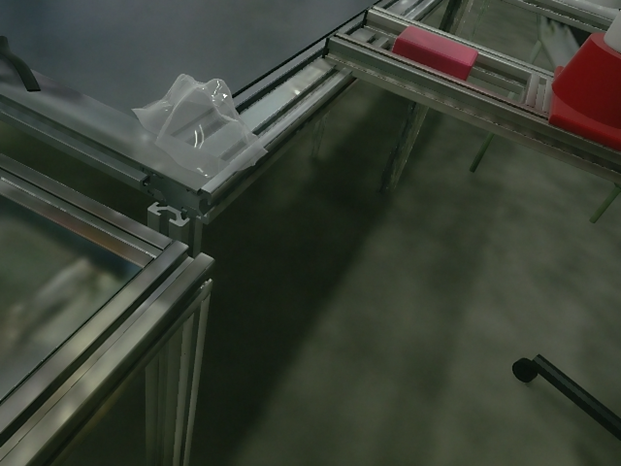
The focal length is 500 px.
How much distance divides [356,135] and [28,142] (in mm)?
1142

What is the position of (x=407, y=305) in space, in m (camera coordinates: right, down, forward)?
(0.264, 0.198, 1.358)

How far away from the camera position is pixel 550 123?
489 millimetres

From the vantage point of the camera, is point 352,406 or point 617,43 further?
point 352,406

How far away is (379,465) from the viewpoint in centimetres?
101.6

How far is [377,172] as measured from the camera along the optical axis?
1.808 metres

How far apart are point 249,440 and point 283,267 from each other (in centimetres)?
48.9

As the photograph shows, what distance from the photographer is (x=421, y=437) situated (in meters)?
1.082

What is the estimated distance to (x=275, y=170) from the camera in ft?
5.509

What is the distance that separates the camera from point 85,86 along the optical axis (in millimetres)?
401

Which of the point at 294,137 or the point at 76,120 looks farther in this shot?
the point at 294,137

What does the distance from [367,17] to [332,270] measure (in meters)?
0.851

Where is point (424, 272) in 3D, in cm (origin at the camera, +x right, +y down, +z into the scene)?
(33.8, 11.7, 147.1)

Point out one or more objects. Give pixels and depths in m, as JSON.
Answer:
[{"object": "clear bag", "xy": [184, 124], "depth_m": 0.351}]

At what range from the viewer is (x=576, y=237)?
5.847 feet

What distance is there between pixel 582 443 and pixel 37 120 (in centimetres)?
128.6

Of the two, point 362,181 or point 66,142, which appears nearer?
point 66,142

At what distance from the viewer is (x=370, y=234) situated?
5.063ft
